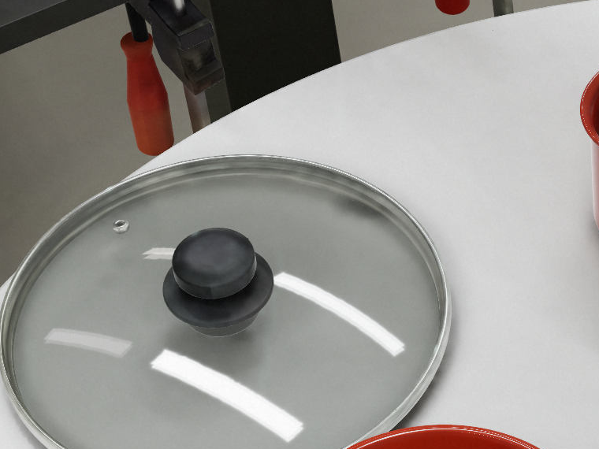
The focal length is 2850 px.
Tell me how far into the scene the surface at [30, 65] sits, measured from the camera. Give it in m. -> around 2.87 metres
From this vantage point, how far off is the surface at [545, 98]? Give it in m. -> around 1.66 metres
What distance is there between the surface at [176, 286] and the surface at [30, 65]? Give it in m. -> around 1.37 metres
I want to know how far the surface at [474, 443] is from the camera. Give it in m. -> around 1.41 metres
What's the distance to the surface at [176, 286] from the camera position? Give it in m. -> around 1.52 metres
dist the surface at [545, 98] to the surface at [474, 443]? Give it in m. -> around 0.31 metres
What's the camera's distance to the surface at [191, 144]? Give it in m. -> around 1.66 metres
